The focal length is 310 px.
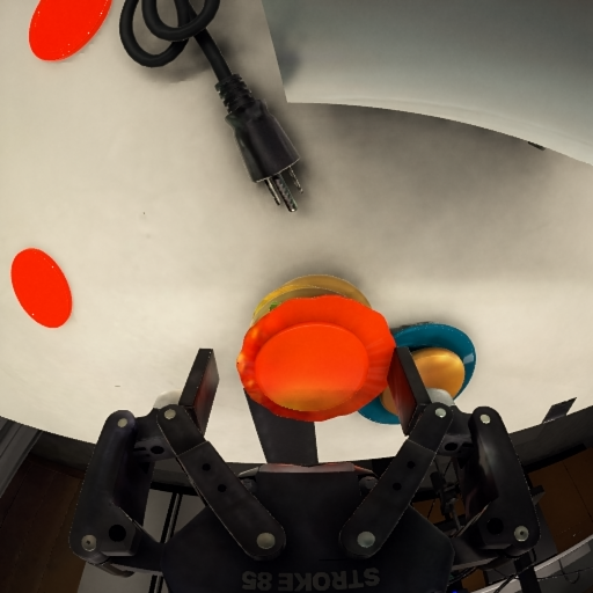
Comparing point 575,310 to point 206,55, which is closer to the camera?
point 206,55

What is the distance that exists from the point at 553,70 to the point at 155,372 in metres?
0.257

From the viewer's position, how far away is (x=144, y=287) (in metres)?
0.180

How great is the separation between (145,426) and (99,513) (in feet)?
0.133

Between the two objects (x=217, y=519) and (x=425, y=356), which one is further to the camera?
(x=425, y=356)

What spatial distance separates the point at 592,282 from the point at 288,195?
0.262 m

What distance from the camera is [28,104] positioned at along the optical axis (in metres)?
0.116

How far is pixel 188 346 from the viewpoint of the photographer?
202mm

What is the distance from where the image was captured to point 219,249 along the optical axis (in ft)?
0.554

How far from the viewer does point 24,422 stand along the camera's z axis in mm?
276

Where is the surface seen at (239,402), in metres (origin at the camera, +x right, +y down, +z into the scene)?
(-0.045, 0.083, 0.227)

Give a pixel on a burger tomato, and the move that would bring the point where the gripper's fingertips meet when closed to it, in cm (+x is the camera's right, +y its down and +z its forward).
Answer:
(326,341), offset (0.9, -0.7, -2.4)

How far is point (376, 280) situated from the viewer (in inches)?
6.99

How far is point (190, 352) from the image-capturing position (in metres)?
0.204

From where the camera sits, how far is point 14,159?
13.3 cm

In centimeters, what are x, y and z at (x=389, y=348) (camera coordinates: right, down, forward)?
(4.5, 2.5, 14.1)

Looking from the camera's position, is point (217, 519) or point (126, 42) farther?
point (126, 42)

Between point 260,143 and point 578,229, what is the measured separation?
0.750 ft

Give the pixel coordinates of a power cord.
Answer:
[261, 155]
